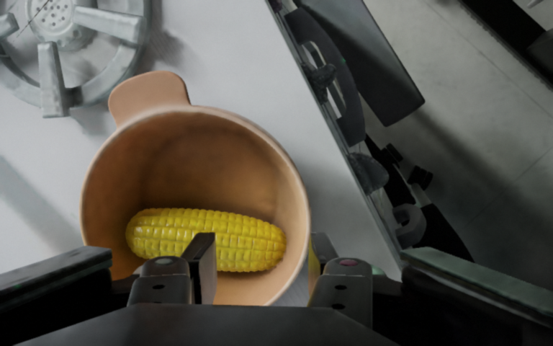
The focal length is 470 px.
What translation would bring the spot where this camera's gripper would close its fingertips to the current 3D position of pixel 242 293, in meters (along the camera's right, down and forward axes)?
(-0.014, 0.039, 0.104)

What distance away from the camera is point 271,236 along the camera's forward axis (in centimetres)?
26.9

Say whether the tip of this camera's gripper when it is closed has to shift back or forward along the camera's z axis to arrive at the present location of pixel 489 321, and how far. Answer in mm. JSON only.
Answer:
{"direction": "back", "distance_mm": 75}

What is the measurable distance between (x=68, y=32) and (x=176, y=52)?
2.86 inches

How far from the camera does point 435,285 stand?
0.108m

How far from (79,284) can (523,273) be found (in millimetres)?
1223

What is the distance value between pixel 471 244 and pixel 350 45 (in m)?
0.802

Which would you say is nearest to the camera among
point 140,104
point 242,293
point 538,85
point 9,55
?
point 140,104

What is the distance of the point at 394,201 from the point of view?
2.421 ft

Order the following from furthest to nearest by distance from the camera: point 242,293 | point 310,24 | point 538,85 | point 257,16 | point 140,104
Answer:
point 538,85 > point 310,24 > point 257,16 > point 242,293 > point 140,104

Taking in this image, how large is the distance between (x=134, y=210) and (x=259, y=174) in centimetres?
7.8

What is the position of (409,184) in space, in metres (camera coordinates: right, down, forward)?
(0.318, 0.027, 1.133)

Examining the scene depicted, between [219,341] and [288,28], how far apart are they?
15.15 inches

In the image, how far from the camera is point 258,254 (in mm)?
264

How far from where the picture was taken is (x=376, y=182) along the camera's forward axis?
34.4 centimetres

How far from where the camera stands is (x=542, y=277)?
3.688ft

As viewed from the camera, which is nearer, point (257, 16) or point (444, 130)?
point (257, 16)

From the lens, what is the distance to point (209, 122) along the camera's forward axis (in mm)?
268

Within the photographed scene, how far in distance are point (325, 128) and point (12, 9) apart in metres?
0.232

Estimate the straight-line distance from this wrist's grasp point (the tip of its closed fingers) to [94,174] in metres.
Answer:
0.115

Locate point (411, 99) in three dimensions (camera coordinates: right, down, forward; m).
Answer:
(0.146, -0.079, 0.512)

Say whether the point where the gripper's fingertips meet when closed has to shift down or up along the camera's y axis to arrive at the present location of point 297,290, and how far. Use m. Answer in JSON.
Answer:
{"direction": "down", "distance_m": 0.049}

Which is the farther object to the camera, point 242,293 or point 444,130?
point 444,130

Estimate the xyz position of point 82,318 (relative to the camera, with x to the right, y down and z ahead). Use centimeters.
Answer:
(-4.6, 3.4, 11.2)

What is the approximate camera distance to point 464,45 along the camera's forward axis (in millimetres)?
1092

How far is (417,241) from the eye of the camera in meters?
0.420

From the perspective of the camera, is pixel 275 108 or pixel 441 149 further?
pixel 441 149
